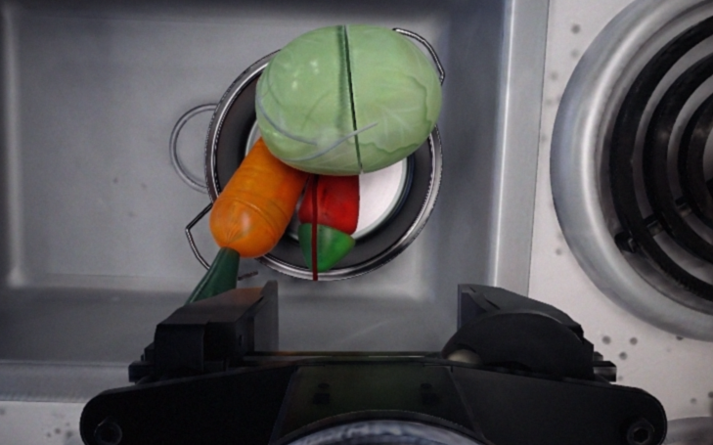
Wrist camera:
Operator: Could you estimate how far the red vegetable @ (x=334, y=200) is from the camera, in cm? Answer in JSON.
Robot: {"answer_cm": 23.9}
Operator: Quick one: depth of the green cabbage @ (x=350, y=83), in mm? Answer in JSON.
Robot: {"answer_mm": 211}
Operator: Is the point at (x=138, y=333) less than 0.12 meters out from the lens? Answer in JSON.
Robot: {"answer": false}
